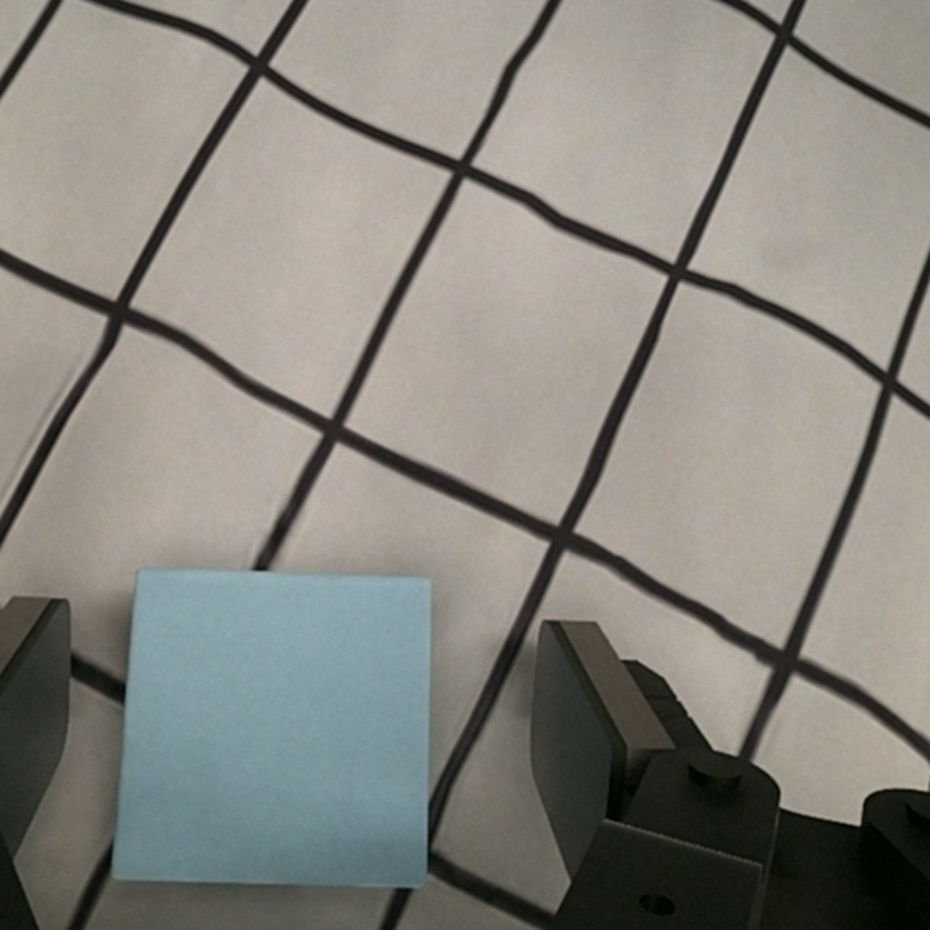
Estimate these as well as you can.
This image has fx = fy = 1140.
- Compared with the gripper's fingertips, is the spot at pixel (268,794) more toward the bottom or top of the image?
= bottom
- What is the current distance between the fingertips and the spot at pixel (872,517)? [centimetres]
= 9.1
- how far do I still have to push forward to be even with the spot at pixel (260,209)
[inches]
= 1.6
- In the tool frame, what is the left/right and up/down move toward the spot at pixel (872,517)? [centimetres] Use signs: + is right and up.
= 8.7, 1.4
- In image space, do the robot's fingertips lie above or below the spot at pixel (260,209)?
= below
